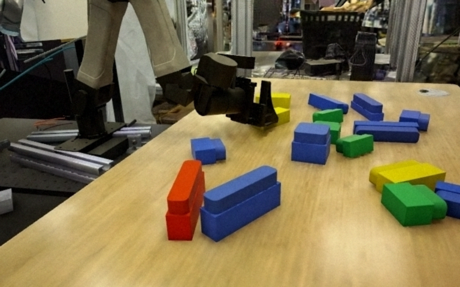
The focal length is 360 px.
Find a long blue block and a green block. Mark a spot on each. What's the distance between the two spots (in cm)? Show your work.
Long blue block: at (362, 100), depth ≈ 92.9 cm
Green block: at (352, 144), depth ≈ 68.1 cm
Difference in the image plane ≈ 15.8 cm
Depth difference = 92.9 - 68.1 = 24.8 cm
Total distance = √(difference in the image plane² + depth difference²) = √(15.8² + 24.8²) = 29.4 cm
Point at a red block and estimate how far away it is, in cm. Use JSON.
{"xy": [192, 183], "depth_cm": 49.0}
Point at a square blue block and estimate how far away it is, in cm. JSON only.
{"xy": [316, 140], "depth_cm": 65.7}
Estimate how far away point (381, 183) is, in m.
0.557
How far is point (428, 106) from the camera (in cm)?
98.7
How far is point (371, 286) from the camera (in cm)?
38.5
